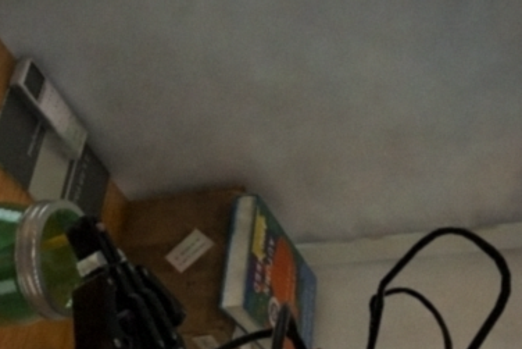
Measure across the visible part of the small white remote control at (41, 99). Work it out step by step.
Real size ≈ 13.0 cm
Edge pixels: (16, 65), (81, 152)
Size in the image = √((81 − 16)² + (152 − 65)²) = 109 px
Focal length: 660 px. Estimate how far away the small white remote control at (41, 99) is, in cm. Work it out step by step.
Distance from the camera = focal length × real size ÷ size in the image = 660 × 13.0 ÷ 109 = 78.7 cm
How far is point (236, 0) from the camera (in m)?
0.635
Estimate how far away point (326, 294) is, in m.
1.012
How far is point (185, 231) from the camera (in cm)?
87.3
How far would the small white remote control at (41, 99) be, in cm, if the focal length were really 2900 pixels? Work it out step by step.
Distance from the camera = focal length × real size ÷ size in the image = 2900 × 13.0 ÷ 109 = 345.9 cm
